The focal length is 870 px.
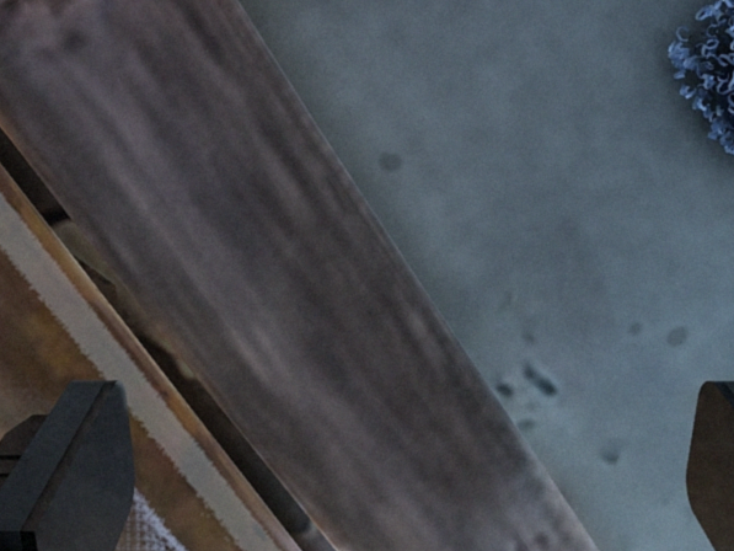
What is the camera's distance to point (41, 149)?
23.0 cm

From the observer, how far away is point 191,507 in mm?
279

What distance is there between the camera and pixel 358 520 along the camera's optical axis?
267mm

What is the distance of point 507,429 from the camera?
285mm

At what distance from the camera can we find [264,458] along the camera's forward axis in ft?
0.896

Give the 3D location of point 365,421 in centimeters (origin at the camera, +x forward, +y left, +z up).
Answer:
(25.2, 0.0, -4.2)

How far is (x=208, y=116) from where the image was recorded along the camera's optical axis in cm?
22.5

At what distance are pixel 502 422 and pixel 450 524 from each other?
38 mm

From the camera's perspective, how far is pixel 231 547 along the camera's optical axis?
0.287m

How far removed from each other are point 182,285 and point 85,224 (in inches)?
1.30

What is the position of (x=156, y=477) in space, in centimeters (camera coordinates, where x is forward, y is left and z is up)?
(27.2, 6.6, -6.3)

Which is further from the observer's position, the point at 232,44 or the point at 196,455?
the point at 196,455

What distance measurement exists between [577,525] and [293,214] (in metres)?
0.155

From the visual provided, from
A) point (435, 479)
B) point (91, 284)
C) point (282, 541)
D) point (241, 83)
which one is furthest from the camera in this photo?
point (282, 541)

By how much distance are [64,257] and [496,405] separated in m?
0.147

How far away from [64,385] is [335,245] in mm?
91

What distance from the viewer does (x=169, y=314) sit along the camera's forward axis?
0.247 meters

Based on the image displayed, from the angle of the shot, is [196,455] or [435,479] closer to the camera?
[435,479]

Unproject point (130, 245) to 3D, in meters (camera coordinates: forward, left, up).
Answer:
(0.236, 0.064, 0.008)

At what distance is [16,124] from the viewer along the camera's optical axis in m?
0.229

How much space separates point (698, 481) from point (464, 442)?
140 millimetres

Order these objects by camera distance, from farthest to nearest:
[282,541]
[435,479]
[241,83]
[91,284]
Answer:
[282,541] → [91,284] → [435,479] → [241,83]

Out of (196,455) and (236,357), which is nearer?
(236,357)
